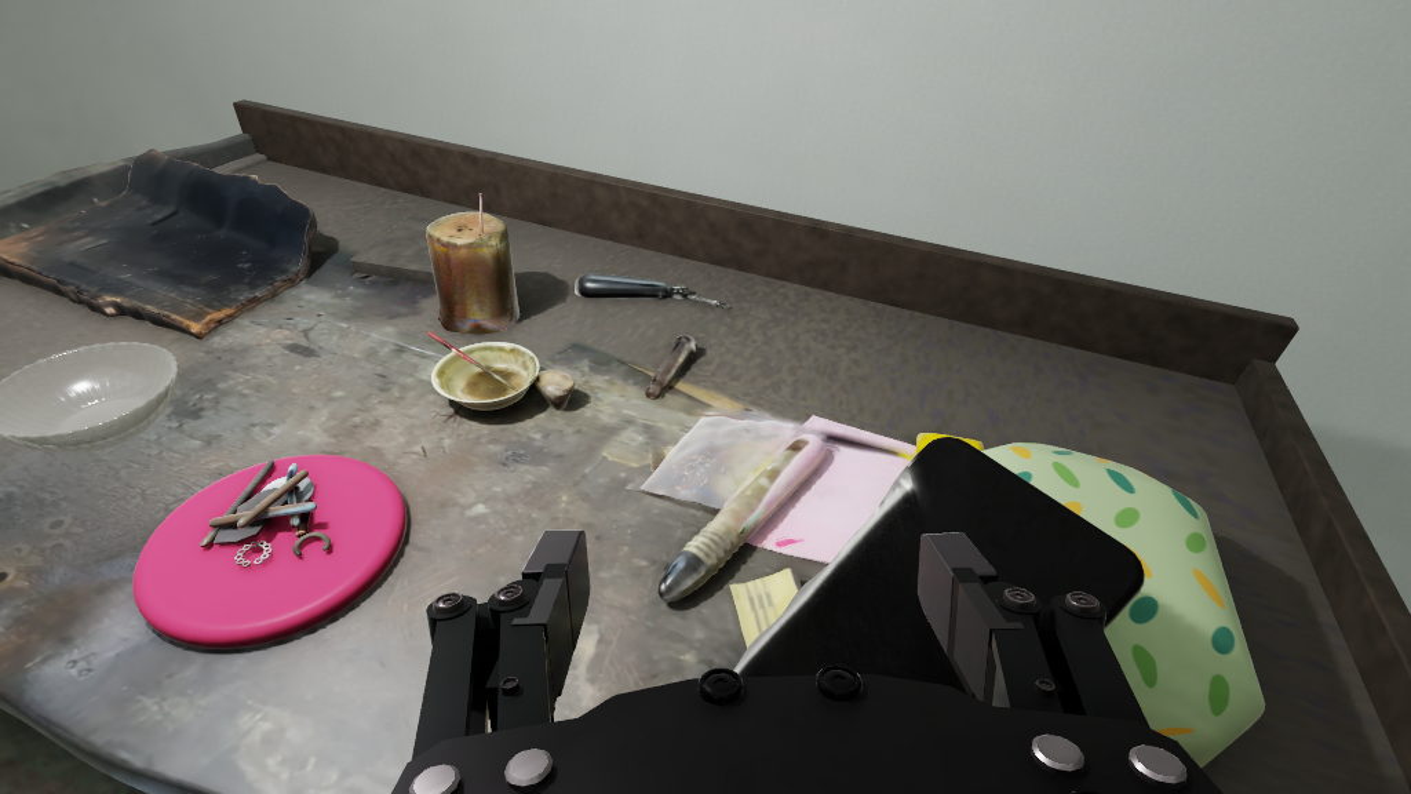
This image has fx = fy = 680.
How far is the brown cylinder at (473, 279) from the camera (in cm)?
51.3
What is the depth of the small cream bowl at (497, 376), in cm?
44.3
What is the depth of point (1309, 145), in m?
0.744
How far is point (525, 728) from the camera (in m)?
0.085
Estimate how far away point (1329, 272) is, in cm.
80.2
